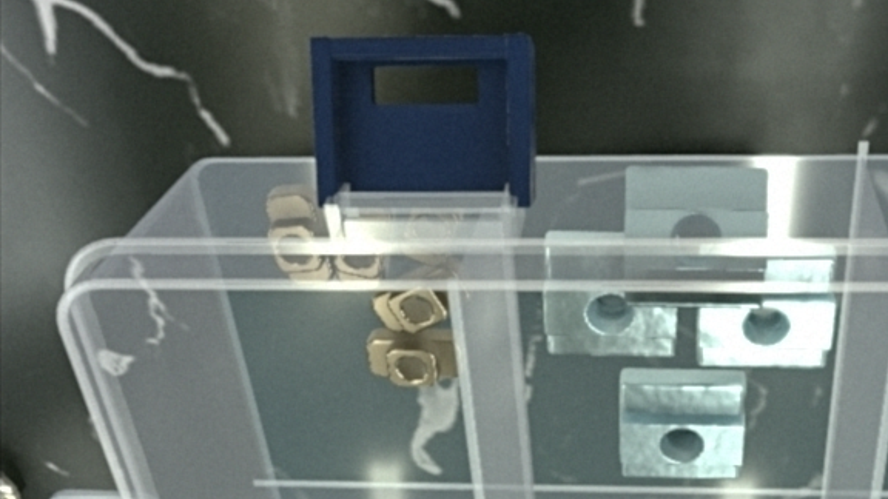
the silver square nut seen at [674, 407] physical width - 20mm
